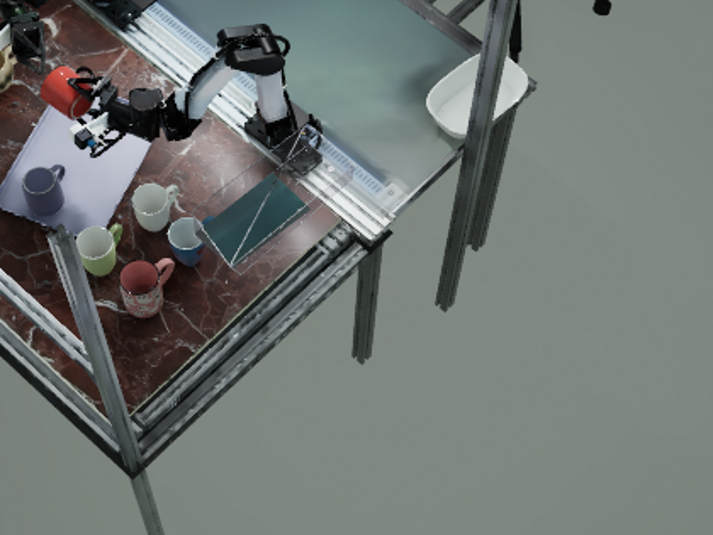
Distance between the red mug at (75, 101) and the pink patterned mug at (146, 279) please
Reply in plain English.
Straight-line distance, the red mug at (75, 101) to the pink patterned mug at (146, 279): 0.42 m.

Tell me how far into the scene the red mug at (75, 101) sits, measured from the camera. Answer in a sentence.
The red mug at (75, 101) appears at a camera distance of 2.99 m.

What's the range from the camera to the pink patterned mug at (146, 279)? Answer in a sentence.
The pink patterned mug at (146, 279) sits 3.08 m from the camera.

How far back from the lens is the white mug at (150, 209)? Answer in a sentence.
The depth of the white mug at (150, 209) is 3.18 m.

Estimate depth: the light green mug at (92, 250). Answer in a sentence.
Along the camera's viewing axis, the light green mug at (92, 250) is 3.12 m out.

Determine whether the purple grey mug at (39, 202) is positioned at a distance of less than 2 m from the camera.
No

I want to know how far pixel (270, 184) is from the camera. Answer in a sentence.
The camera is separated from pixel (270, 184) by 2.84 m.

